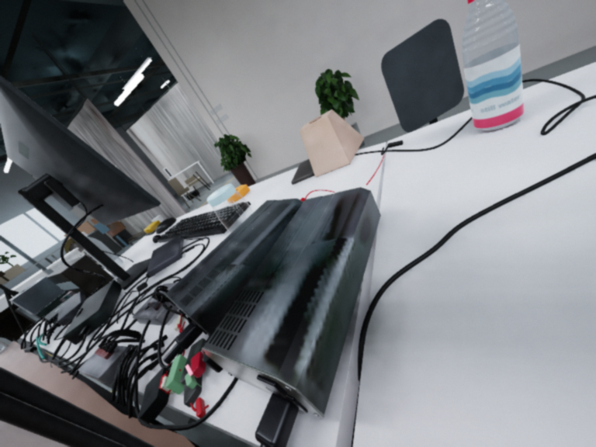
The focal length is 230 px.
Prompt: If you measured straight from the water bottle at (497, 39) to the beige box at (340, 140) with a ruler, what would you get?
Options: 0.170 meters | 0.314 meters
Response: 0.314 meters

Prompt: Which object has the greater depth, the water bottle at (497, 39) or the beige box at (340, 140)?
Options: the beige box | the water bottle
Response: the beige box

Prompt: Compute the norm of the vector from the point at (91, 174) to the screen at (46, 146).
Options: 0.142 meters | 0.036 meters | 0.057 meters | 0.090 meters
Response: 0.090 meters

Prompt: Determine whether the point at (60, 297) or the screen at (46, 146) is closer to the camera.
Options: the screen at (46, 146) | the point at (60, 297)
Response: the screen at (46, 146)

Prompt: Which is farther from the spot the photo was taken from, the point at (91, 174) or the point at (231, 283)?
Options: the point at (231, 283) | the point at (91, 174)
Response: the point at (91, 174)

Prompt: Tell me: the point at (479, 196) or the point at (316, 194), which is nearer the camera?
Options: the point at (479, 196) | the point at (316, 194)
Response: the point at (479, 196)

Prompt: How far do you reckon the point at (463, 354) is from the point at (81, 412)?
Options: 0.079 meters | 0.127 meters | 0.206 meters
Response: 0.206 meters

